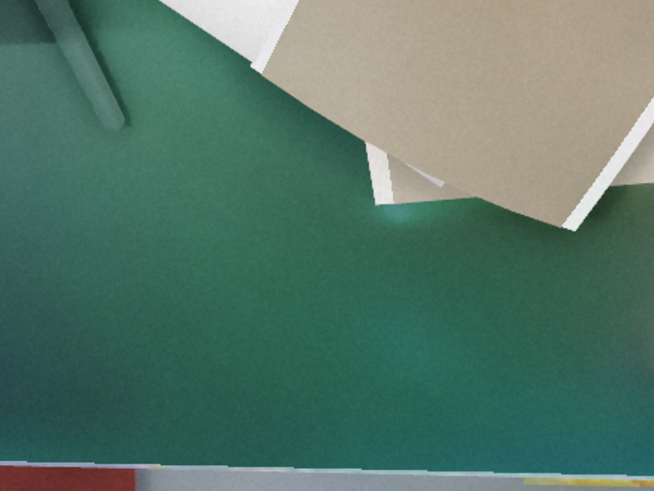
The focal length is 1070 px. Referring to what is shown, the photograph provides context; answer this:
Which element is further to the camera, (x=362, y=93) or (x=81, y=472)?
(x=81, y=472)

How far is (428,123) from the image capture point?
0.262 metres

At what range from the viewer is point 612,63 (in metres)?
0.257

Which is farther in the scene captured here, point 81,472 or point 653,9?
point 81,472

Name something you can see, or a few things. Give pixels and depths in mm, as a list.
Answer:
- narrow strip (93, 84): 272 mm

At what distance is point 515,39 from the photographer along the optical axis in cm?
25.2

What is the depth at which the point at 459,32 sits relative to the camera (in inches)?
9.92

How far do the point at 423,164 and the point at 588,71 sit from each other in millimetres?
45

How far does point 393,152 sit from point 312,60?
3.0cm

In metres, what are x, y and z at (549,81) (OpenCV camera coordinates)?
(0.053, -0.039, 0.257)

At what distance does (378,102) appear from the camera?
10.29 inches

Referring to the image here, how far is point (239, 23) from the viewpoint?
266mm

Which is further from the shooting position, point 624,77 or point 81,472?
point 81,472

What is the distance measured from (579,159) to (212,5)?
0.099 metres

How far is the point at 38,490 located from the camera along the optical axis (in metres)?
1.186

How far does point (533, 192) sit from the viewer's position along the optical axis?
0.896ft

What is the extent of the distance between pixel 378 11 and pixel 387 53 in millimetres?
10

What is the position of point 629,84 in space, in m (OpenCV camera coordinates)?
(0.073, -0.039, 0.261)
